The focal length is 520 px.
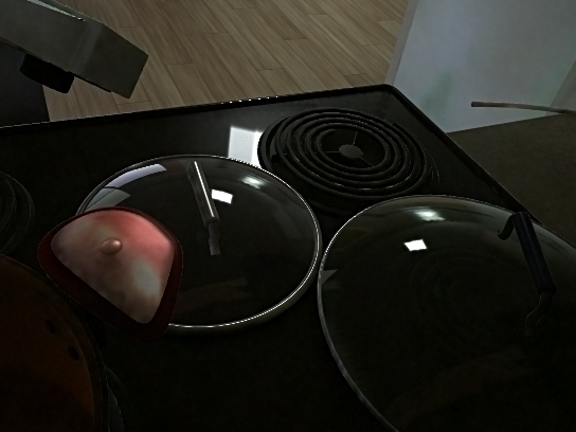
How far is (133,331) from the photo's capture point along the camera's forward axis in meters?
0.236

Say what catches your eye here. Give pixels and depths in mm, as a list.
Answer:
- glass lid [466, 329]: 391 mm

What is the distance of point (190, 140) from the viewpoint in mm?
624

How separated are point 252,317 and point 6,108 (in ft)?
2.109

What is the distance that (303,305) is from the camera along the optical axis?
0.467 meters

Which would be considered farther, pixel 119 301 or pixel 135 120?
pixel 135 120

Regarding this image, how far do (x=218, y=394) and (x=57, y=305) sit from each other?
0.176 metres

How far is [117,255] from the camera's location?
0.845ft

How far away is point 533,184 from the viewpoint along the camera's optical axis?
0.717 metres

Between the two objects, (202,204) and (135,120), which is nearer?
(202,204)

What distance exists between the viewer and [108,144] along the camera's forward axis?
596 millimetres

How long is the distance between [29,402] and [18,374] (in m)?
0.020

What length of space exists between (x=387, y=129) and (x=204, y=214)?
0.318 meters

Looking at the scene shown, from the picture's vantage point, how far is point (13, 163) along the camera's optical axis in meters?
0.550

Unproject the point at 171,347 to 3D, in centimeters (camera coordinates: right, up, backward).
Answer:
(-9.4, -10.6, -41.8)

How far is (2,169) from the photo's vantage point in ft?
1.774

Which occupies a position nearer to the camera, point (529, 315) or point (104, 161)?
point (529, 315)

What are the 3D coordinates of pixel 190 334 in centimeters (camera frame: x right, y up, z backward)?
(-8.0, -9.6, -42.2)
